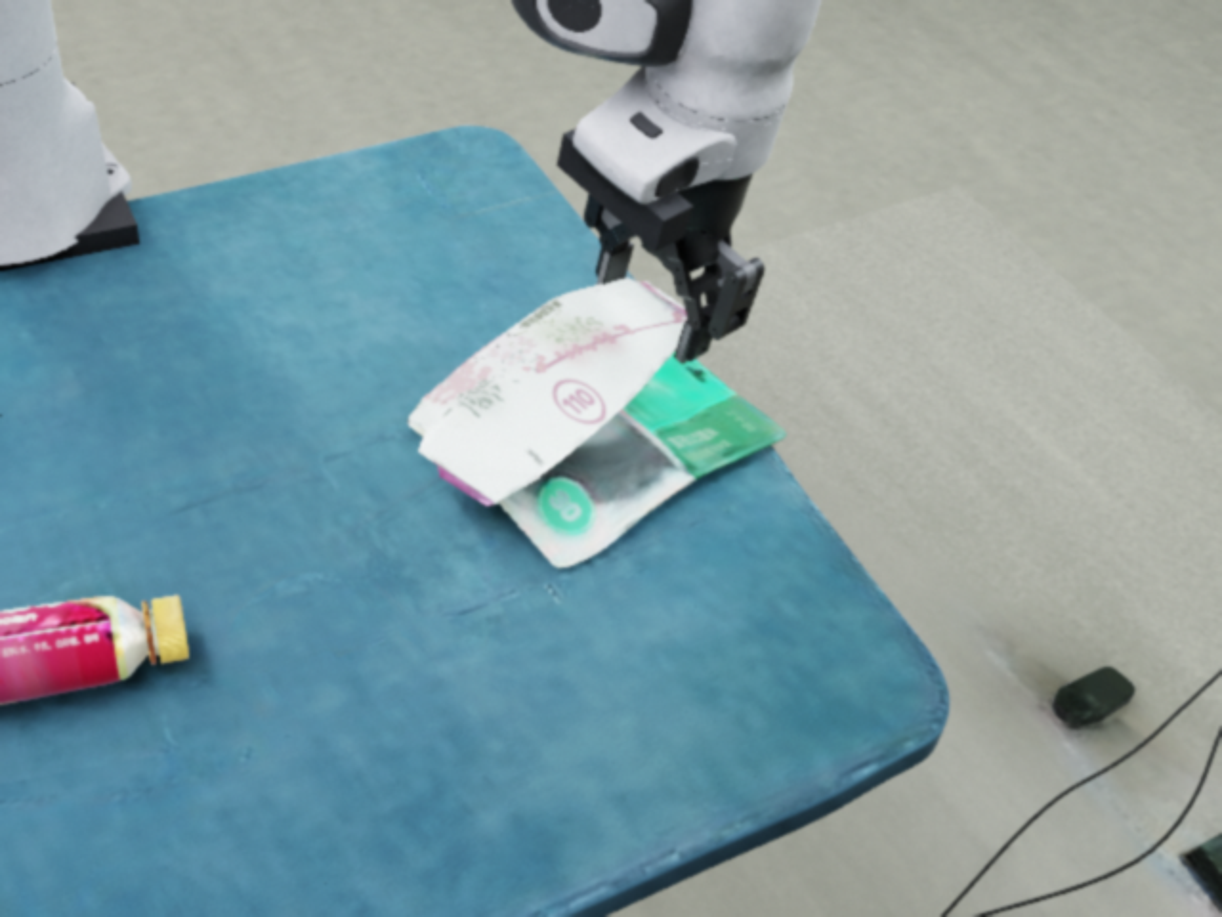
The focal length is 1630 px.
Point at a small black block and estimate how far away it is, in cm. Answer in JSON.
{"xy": [1095, 698], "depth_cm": 194.2}
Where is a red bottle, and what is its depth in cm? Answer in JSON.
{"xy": [102, 644], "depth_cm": 92.7}
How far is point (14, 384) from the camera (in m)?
1.129
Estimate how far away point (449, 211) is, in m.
1.315
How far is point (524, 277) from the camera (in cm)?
126.5
